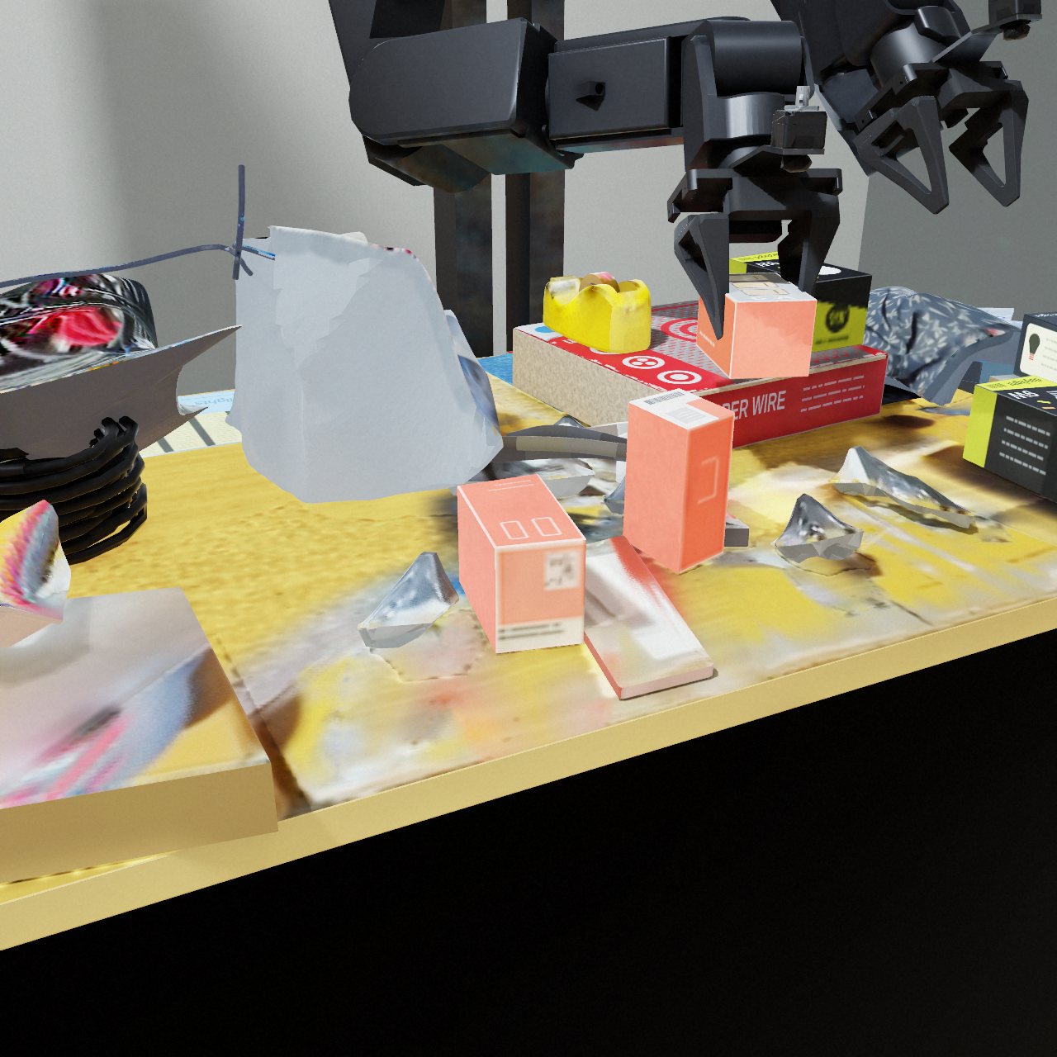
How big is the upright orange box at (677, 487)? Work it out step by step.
Physical span ≈ 11.1 cm
Edges: (674, 571), (682, 389)
Span in pixels = √((682 − 674)² + (571 − 389)²) = 182 px
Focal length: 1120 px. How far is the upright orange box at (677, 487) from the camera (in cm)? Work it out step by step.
Distance from the camera = focal length × physical span / span in pixels = 1120 × 11.1 / 182 = 68.3 cm
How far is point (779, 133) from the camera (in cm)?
64.7
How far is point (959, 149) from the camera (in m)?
0.890
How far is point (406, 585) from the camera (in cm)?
55.4
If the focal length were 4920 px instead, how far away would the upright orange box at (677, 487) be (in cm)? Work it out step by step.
Distance from the camera = focal length × physical span / span in pixels = 4920 × 11.1 / 182 = 300.1 cm
